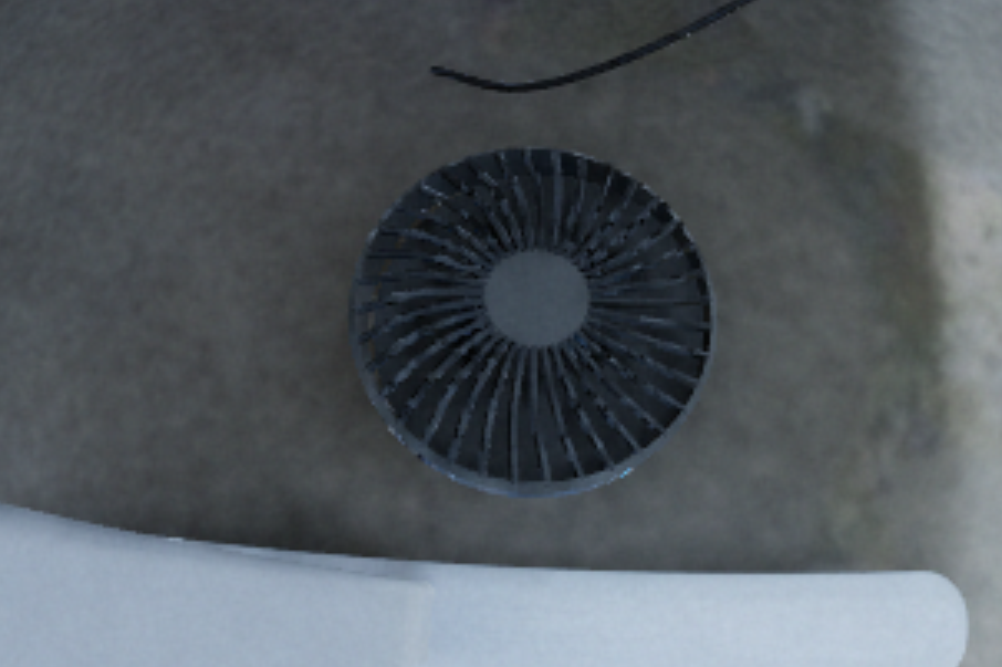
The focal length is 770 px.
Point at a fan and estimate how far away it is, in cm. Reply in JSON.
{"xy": [489, 316], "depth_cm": 40.7}
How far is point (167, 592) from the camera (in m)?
0.14
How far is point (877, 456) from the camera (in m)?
0.46
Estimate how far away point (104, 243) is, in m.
0.55
